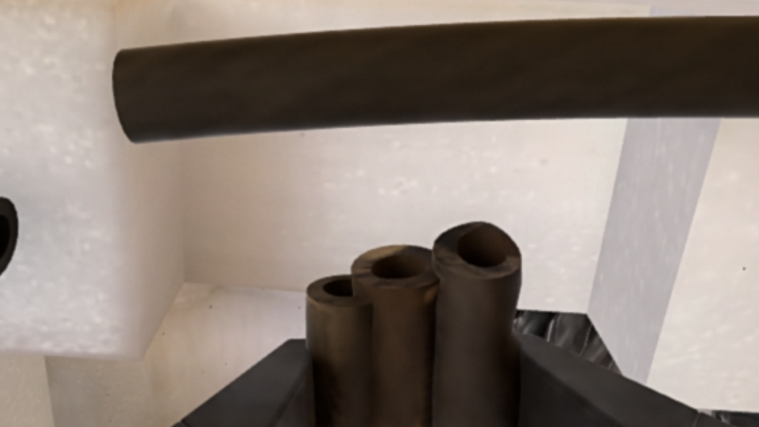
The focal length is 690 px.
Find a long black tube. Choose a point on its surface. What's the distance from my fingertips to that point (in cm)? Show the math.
Where the fingertips would meet: at (401, 369), depth ≈ 10.8 cm
Long black tube: at (708, 57), depth ≈ 7.4 cm
Ahead = object depth - fingertip depth = 7.4 - 10.8 = -3.4 cm
Right of the fingertips ≈ 2.9 cm
Down from the fingertips ≈ -4.2 cm
Distance = sqrt(ahead^2 + right^2 + down^2) = sqrt((-3.4)^2 + 2.9^2 + (-4.2)^2) = 6.1 cm
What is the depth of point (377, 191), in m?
0.123
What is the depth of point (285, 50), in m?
0.078
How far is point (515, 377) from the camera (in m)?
0.095
